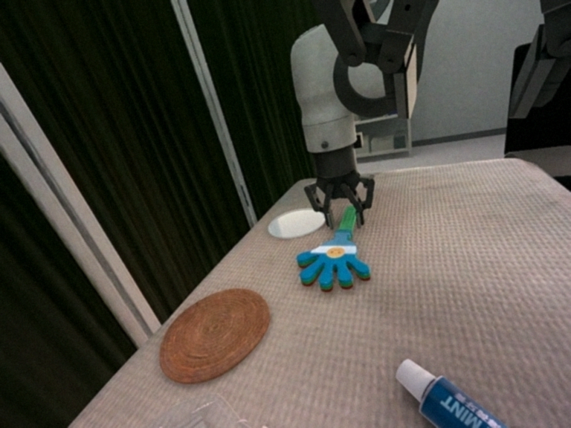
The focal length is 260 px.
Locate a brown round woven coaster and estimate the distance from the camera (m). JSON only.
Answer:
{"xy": [229, 330], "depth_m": 0.372}

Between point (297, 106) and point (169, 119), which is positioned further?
point (297, 106)

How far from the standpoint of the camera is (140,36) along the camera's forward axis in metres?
0.581

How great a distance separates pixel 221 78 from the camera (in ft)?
2.585

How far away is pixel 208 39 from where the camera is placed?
2.437 ft

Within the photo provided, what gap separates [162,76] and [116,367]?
25.14 inches

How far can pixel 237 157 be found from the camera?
0.867 meters

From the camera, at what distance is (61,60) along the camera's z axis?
0.435 meters

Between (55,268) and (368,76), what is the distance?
0.529 m

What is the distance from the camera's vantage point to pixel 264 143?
3.002ft

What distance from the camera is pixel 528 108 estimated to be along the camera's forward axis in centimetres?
12.9

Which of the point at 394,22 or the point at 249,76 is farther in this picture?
the point at 249,76

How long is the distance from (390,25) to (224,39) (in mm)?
822

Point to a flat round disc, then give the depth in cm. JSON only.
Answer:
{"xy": [308, 225], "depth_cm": 61.3}

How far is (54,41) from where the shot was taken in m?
0.427

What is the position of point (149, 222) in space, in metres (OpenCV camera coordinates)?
(-0.297, 0.019, 0.567)

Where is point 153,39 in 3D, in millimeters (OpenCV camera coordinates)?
(-311, -411, 610)

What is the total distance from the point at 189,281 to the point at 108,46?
0.536m

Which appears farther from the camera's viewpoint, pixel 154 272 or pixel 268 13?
pixel 268 13
